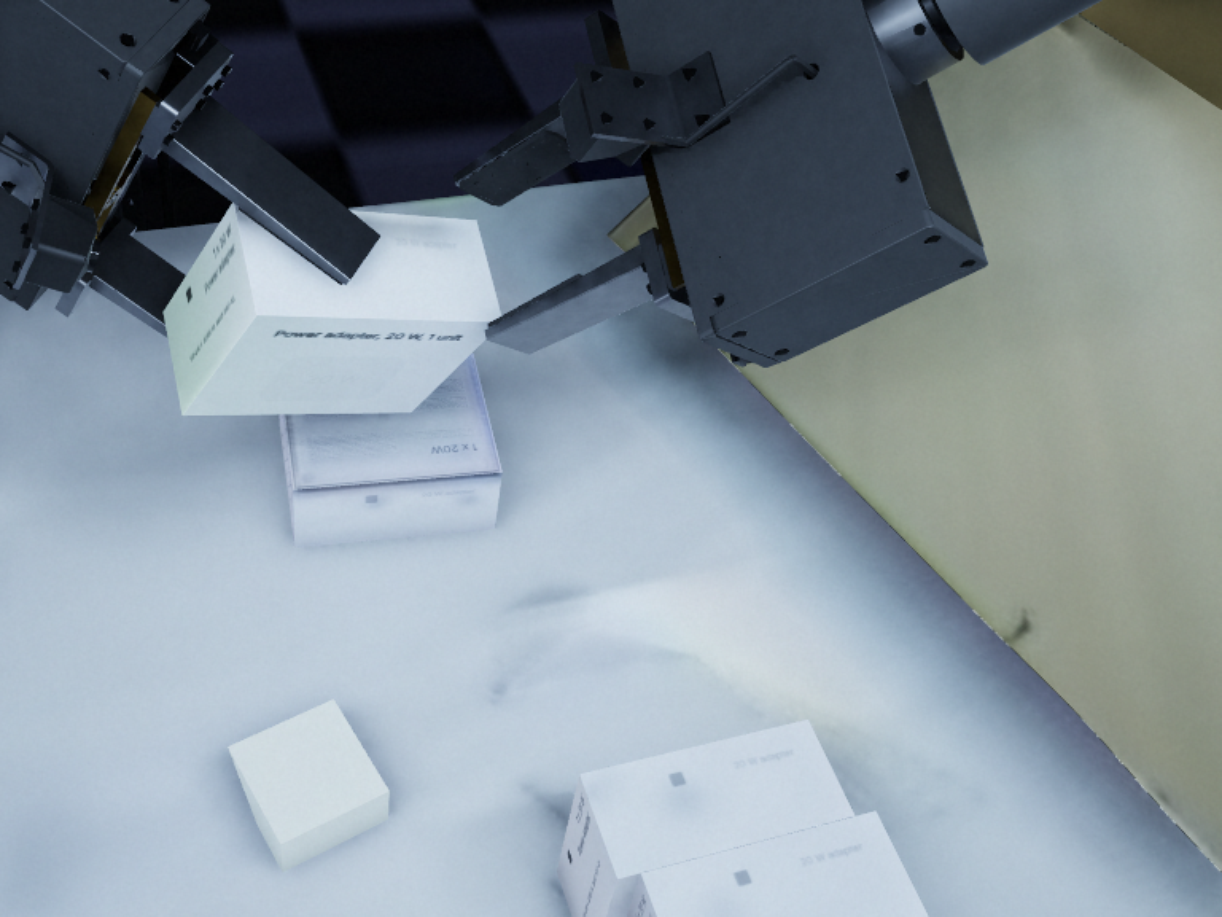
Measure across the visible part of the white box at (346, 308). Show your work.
True size ≈ 12.6 cm
Opposite edges: (165, 308), (499, 308)
Size in pixels = 499 - 165 = 334 px
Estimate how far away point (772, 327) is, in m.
0.46
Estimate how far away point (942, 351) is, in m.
0.71
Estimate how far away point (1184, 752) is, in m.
0.61
